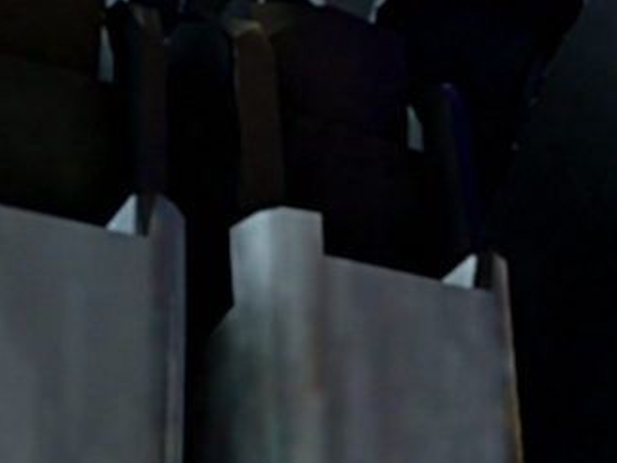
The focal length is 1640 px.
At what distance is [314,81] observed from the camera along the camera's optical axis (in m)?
0.098

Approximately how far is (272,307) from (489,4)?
0.061 metres

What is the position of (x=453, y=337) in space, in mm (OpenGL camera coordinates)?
(7, -5, -83)

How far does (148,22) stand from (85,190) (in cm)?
1.1

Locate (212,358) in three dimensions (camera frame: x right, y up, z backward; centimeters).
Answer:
(-0.5, -0.6, -8.3)

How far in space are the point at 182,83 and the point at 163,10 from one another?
0.028m

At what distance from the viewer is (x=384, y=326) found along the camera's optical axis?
0.268ft

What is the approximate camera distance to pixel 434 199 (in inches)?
3.80

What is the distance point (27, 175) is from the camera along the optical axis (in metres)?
0.081

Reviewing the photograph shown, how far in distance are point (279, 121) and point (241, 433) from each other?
2.2cm

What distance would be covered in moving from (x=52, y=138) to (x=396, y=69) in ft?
0.087

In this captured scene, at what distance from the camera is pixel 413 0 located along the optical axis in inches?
5.20

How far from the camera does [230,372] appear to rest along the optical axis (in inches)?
3.17

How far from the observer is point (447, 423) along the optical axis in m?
0.081

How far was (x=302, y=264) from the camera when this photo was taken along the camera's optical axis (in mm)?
81

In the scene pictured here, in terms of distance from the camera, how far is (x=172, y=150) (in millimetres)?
95

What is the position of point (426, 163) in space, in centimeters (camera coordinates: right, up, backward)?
(0.7, 0.4, -9.7)
